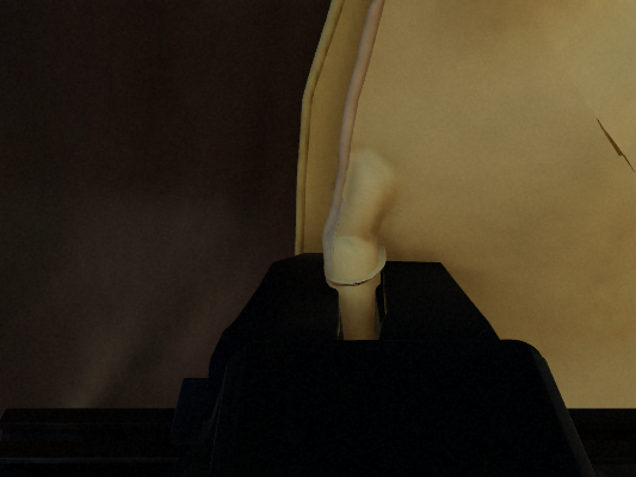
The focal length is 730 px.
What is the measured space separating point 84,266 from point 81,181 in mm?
28

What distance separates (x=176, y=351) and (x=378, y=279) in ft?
0.39

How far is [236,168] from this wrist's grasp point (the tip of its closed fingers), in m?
0.06

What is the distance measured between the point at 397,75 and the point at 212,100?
73 mm

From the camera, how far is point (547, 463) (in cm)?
5.2

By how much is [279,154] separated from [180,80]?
0.097 feet

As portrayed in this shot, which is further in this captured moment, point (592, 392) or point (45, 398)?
point (45, 398)

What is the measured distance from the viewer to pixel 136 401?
23.4 centimetres

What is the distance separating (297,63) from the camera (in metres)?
0.17

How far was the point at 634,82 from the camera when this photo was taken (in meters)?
0.11

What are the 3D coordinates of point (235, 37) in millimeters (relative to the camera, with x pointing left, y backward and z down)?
(18, -163, -45)

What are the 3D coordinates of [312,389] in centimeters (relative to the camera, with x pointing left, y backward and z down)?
(0.0, -5.9, 1.2)

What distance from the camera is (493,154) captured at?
0.11 metres

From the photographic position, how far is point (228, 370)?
63 millimetres

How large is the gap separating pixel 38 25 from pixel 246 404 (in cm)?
13.2

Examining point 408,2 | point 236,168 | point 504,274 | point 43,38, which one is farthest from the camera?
point 236,168

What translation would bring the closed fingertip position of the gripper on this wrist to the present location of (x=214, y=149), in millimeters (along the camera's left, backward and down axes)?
(31, -43, -31)

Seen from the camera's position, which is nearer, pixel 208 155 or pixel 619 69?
pixel 619 69

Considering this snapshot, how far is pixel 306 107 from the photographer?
0.13 m

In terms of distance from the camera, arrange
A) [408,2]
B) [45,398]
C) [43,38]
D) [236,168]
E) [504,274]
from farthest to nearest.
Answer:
[45,398]
[236,168]
[43,38]
[504,274]
[408,2]

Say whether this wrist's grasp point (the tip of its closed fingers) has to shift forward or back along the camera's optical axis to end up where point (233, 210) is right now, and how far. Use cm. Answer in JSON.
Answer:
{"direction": "forward", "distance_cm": 5.3}

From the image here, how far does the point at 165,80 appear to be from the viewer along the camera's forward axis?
0.17 m

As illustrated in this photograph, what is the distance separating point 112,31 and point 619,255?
114mm

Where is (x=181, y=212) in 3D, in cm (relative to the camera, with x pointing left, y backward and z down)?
(3.5, -19.1, -0.7)

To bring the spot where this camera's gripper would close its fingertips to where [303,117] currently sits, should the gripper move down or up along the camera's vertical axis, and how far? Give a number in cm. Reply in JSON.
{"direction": "up", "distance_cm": 3.0}

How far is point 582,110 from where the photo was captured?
107mm

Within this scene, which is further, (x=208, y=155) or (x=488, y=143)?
(x=208, y=155)
